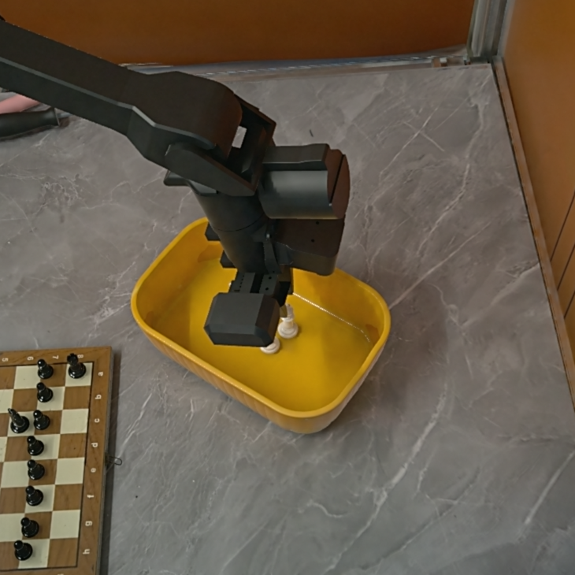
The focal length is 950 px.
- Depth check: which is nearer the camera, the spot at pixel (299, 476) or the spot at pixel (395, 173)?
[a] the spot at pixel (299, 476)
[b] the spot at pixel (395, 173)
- a
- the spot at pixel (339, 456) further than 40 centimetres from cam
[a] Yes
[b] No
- a
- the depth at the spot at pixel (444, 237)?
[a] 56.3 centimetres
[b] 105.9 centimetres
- b
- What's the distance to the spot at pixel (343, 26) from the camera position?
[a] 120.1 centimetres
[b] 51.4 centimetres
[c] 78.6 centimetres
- a
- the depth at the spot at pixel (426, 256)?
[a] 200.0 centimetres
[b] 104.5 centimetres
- b
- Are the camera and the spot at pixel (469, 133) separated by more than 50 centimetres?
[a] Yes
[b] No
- a
